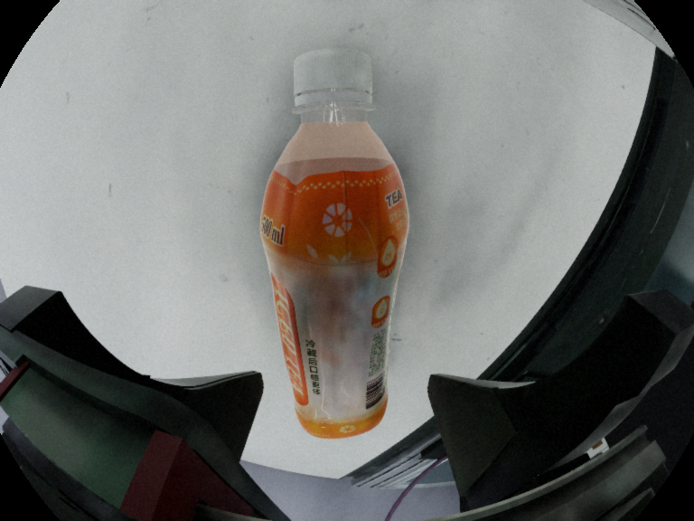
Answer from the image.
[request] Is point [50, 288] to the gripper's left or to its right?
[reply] left
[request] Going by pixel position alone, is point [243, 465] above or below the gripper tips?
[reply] below
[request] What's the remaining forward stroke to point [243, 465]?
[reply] about 8.0 cm
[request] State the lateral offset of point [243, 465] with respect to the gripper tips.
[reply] 18.0 cm left
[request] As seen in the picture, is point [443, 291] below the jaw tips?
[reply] no
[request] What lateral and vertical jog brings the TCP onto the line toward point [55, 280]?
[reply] 32.1 cm left, then 1.3 cm up
